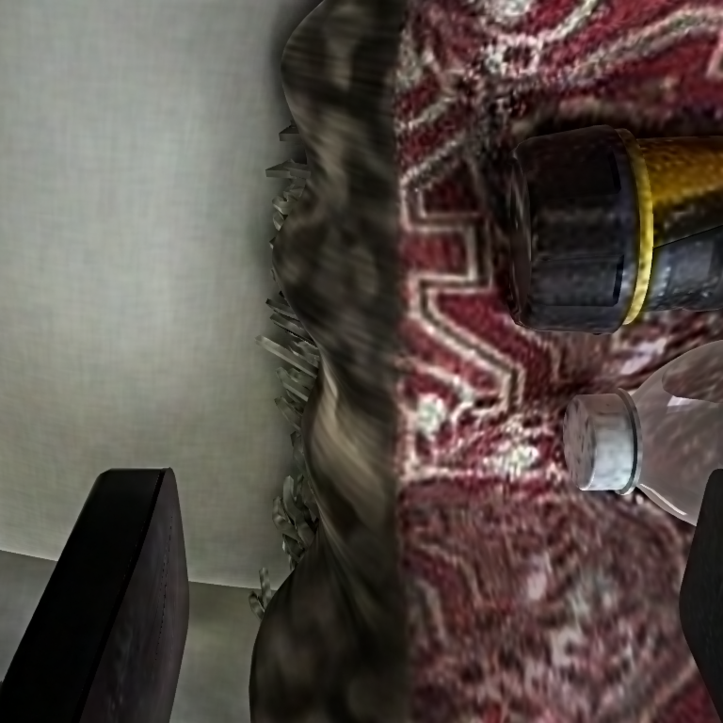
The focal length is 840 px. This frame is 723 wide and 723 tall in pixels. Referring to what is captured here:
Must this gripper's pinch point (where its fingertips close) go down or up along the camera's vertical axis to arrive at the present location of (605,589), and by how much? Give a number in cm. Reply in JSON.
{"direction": "down", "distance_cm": 5.8}

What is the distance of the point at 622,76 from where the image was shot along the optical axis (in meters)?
0.23

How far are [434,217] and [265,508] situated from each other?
0.601 ft

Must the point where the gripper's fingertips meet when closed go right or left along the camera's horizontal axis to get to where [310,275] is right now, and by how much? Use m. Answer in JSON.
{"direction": "left", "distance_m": 0.025}

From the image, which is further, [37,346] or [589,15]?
[37,346]

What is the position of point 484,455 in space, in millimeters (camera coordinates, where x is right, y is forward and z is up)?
(41, 282, -31)

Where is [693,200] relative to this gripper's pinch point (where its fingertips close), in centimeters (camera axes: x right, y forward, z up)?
(7.7, 12.2, 5.8)

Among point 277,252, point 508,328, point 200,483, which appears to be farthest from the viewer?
point 200,483

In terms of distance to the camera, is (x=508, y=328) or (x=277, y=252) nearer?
(x=508, y=328)

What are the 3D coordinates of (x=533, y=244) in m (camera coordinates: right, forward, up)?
(0.044, 0.214, 0.030)

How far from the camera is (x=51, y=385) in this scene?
0.33 m

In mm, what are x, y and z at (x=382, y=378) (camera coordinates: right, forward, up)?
(7, 273, -6)

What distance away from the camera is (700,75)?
0.22m

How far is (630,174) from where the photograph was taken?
0.694 feet

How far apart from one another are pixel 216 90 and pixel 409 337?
0.11 m

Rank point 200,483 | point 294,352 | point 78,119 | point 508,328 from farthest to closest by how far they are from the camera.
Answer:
point 200,483
point 294,352
point 78,119
point 508,328

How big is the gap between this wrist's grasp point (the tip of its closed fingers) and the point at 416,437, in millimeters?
186

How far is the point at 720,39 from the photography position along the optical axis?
21.6 centimetres

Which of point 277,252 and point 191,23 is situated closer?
point 191,23

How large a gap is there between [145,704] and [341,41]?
0.22m

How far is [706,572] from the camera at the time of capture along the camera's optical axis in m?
0.09

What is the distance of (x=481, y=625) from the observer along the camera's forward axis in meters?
0.27

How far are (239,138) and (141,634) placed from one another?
245 mm

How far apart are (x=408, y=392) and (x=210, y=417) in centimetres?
11.0

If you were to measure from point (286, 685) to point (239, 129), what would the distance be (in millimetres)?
199

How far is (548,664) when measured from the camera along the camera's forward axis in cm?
26.4

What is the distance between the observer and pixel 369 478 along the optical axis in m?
0.30
